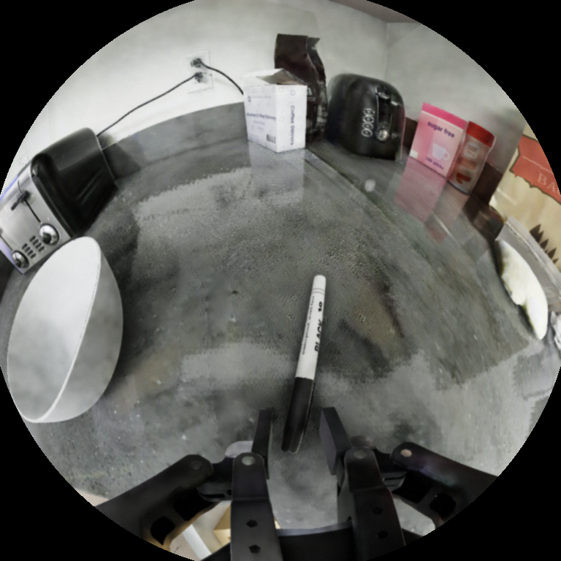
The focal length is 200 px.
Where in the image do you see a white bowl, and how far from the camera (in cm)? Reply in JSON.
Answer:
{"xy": [65, 340], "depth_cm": 12.6}

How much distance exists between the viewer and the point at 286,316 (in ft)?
0.501

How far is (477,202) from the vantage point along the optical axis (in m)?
0.285

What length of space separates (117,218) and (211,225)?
201 millimetres

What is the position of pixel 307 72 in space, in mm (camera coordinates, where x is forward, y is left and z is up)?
(238, -51, 399)

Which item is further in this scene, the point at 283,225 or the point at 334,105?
the point at 334,105

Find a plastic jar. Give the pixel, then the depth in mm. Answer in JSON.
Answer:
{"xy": [458, 176], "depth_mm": 290}

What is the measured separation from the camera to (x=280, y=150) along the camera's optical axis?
0.346m

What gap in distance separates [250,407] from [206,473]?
0.238ft

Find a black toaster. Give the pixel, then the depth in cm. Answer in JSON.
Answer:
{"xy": [362, 128], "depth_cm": 29.0}

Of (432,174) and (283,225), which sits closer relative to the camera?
(283,225)

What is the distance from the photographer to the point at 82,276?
147 millimetres

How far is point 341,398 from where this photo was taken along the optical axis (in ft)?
0.380

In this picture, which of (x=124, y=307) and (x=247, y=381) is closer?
(x=247, y=381)

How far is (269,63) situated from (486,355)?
27.47 inches

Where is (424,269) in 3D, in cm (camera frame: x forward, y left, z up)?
(17.6, -15.2, 1.2)

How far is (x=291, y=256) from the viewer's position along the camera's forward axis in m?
0.187

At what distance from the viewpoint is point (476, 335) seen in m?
0.129

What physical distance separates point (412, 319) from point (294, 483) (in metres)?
0.156

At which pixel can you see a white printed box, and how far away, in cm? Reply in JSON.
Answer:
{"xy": [267, 126], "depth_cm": 32.2}

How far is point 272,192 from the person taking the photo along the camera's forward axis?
253 millimetres
